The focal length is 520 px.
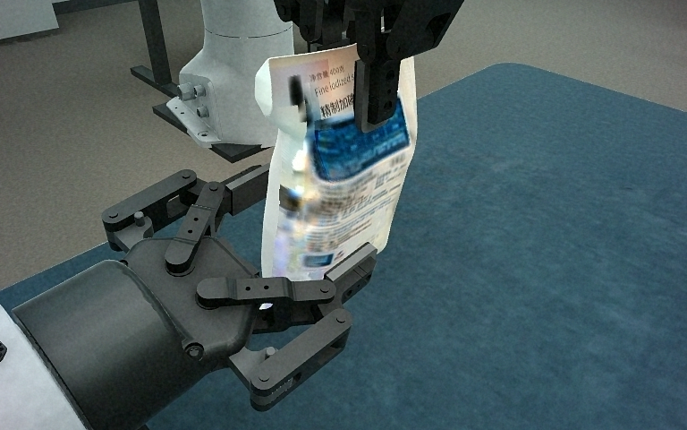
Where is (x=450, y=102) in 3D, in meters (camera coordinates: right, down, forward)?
(0.168, -0.177, 0.826)

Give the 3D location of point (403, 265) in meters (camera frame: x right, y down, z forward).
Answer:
(0.059, 0.049, 0.514)

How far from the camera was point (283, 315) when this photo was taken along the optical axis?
0.889 ft

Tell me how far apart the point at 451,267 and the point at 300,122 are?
0.31m

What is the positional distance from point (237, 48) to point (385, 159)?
0.41 m

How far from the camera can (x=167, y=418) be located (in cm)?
37.7

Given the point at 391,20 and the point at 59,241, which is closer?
the point at 391,20

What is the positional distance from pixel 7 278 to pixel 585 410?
1.66 metres

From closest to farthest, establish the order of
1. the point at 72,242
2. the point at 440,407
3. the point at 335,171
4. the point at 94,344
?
the point at 94,344, the point at 335,171, the point at 440,407, the point at 72,242

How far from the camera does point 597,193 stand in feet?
2.04

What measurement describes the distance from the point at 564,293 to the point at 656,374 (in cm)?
9.8

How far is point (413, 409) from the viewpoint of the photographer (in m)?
0.39

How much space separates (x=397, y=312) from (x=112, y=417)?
0.29 metres

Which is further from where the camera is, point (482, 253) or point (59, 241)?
point (59, 241)

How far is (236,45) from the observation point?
24.74 inches

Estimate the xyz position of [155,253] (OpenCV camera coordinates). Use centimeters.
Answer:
(-9.8, 2.0, 27.2)

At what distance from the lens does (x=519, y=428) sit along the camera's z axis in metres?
0.38

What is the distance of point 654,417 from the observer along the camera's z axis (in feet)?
1.26

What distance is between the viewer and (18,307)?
0.22 meters

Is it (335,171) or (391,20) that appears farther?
(335,171)

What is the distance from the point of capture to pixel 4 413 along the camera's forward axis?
0.602ft

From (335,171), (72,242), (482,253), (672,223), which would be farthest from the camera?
(72,242)

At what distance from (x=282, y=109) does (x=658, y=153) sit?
0.65 m
